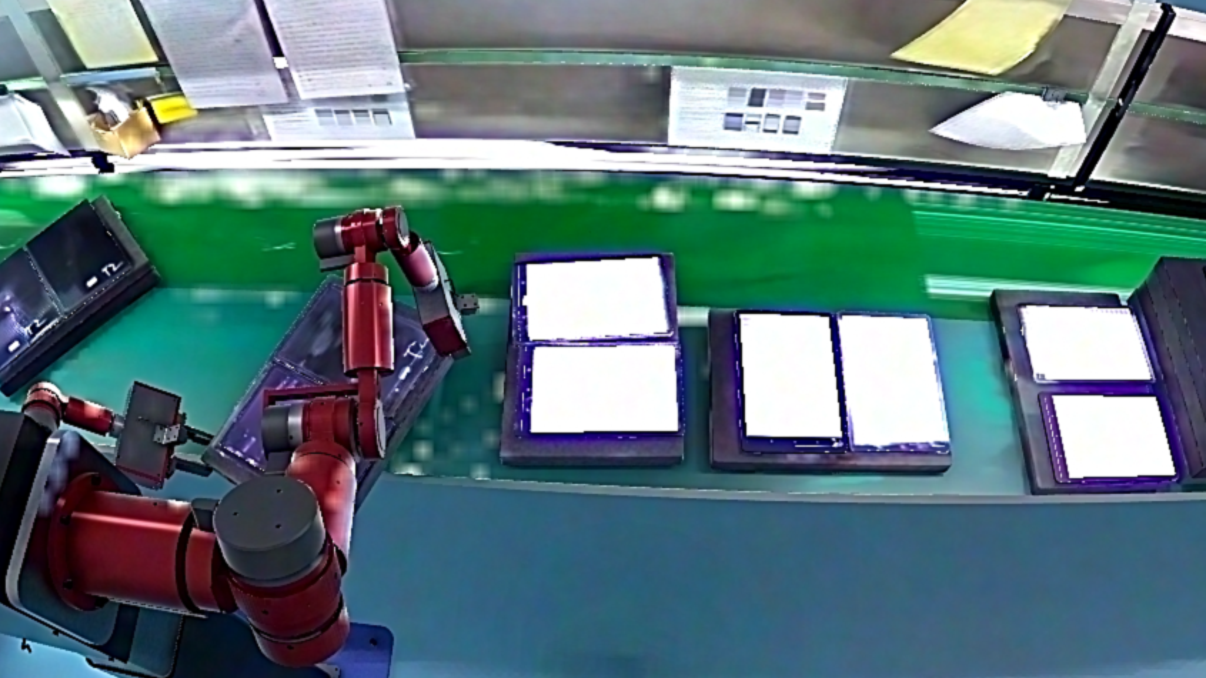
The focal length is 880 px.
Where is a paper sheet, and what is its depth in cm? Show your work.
Location: (725, 107)
Opposite edges: (669, 105), (839, 114)
Span in pixels = √((839 - 669)² + (114 - 105)²) = 170 px
Real span ≈ 30.3 cm
Depth = focal length × real span / span in pixels = 880 × 30.3 / 170 = 156.8 cm
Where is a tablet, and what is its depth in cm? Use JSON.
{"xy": [13, 291], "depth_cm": 146.4}
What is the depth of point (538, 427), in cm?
131.5
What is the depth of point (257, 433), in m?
1.285
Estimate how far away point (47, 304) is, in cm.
144.4
